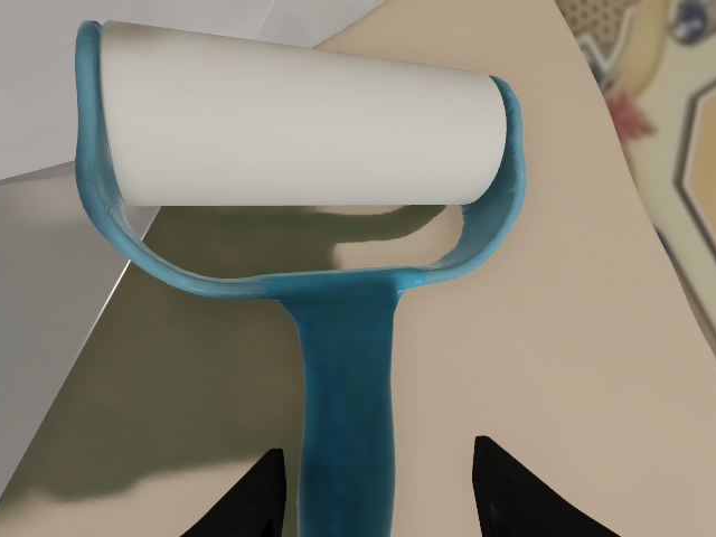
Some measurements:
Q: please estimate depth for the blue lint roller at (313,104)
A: 9.6 cm
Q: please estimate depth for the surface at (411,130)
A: 10.4 cm
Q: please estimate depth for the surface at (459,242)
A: 13.1 cm
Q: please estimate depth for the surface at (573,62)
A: 15.9 cm
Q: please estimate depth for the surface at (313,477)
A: 10.4 cm
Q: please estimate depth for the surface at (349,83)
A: 10.0 cm
